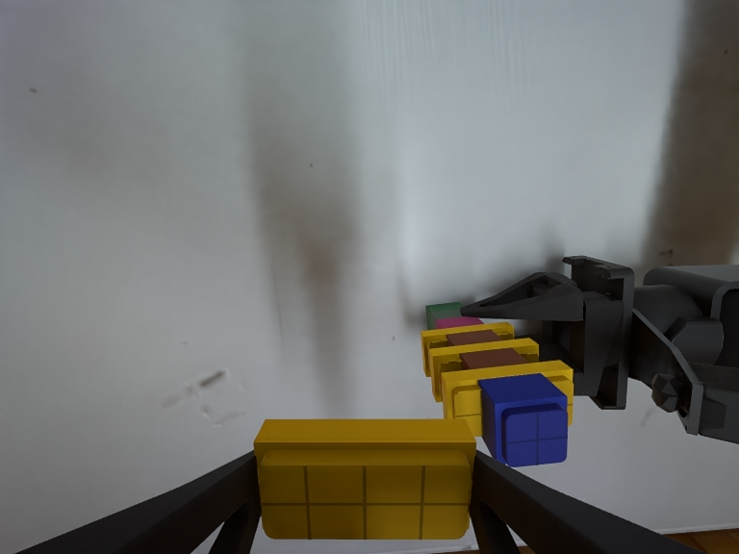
> Do you think the brown square brick at x=472, y=362 or the blue square brick at x=512, y=424 is closer to the camera?
blue square brick
> From the viewpoint of this shot, is the yellow flat brick at x=421, y=475 under 3 cm away?
No.
> Is the spot at x=721, y=140 more than 10 cm from where the picture was taken?
Yes.
> Depth reading at the spot at x=464, y=163? (in centimetres)
24.1
